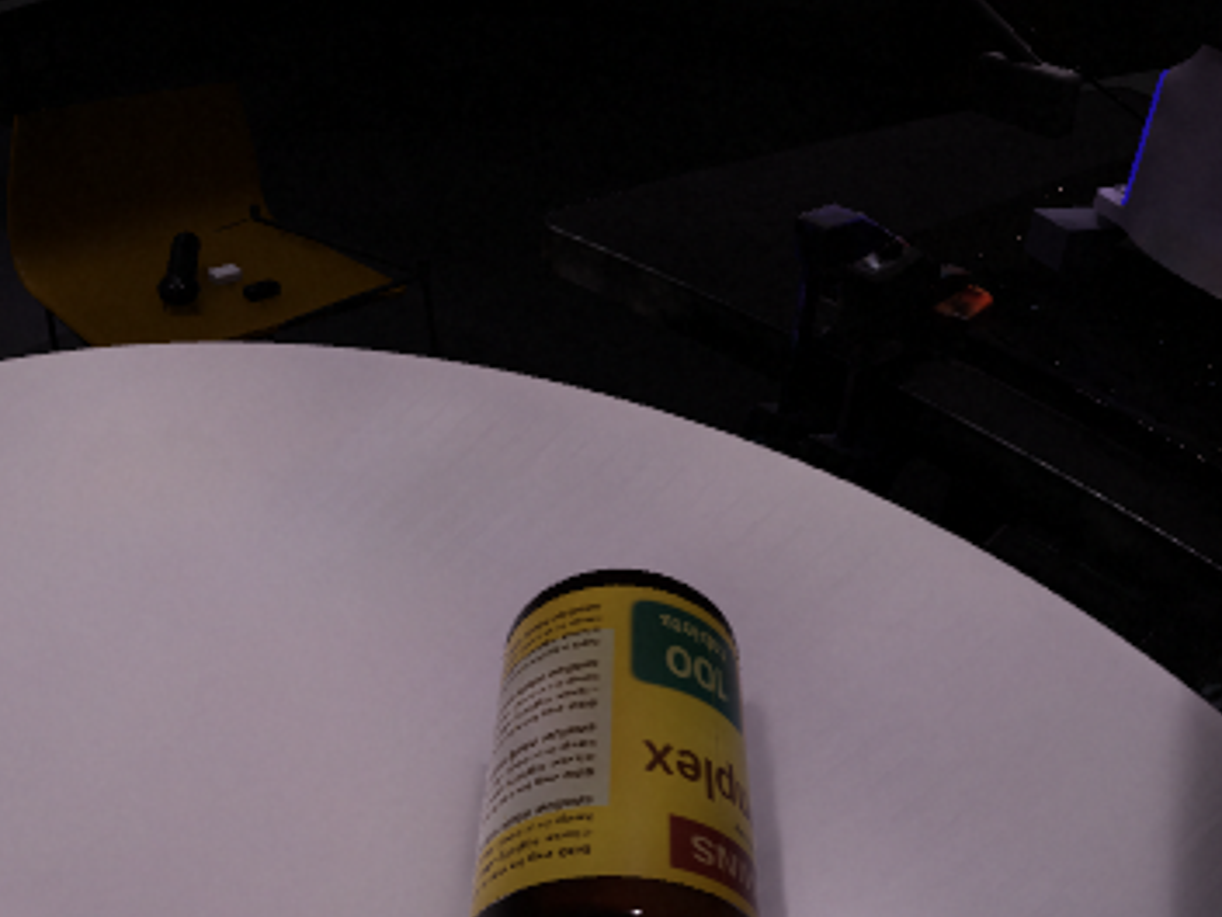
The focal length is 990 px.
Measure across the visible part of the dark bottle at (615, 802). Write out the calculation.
Actual span ≈ 4.7 cm
Endpoints: (483, 800), (753, 805)
Span in pixels = √((753 - 483)² + (805 - 800)²) = 270 px
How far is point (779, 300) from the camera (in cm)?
42.2
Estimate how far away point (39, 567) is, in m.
0.272
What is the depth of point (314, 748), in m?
0.223
